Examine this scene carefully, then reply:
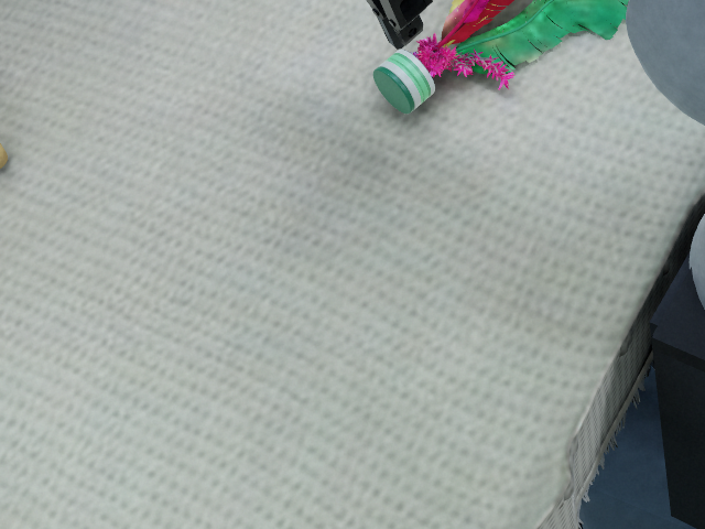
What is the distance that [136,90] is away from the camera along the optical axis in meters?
1.056

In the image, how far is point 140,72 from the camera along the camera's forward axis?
1064 mm

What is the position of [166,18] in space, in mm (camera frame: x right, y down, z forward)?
(-133, -177, 1083)

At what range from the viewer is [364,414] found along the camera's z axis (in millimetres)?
895

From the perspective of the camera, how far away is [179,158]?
1.019 meters

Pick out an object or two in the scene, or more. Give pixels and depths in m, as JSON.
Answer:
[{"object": "colourful feather shuttlecock", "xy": [402, 69], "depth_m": 0.965}]

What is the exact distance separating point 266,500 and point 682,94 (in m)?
0.421

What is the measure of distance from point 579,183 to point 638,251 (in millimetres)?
62

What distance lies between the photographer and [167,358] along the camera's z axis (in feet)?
3.096

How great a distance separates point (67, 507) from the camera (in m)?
0.908

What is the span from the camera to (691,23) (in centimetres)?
52.8

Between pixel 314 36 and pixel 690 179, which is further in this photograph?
pixel 314 36

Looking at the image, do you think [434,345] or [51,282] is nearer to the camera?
[434,345]

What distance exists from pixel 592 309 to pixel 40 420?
0.348m

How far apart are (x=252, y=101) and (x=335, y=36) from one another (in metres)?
0.074

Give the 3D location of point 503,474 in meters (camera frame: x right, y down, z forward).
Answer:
(0.086, 0.119, 0.857)

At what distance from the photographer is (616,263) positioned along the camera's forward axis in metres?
0.907

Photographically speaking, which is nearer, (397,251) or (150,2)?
(397,251)
